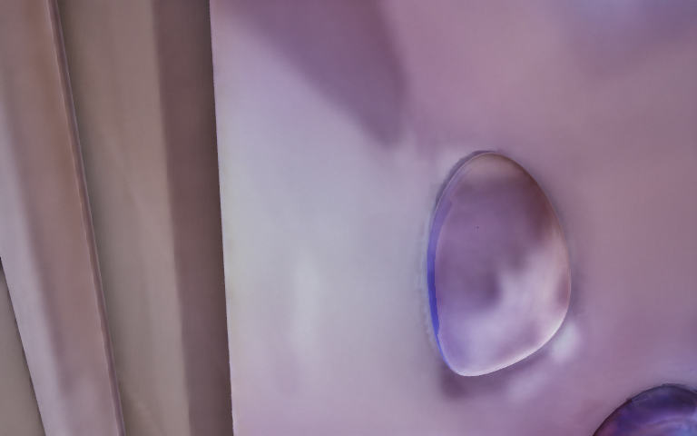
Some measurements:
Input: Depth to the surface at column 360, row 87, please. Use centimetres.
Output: 12.7 centimetres
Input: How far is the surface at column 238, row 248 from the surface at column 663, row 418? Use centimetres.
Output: 10.6 centimetres
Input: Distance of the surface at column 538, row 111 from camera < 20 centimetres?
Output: yes
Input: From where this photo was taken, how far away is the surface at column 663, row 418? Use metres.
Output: 0.162 metres
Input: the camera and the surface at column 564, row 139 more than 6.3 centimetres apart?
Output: yes
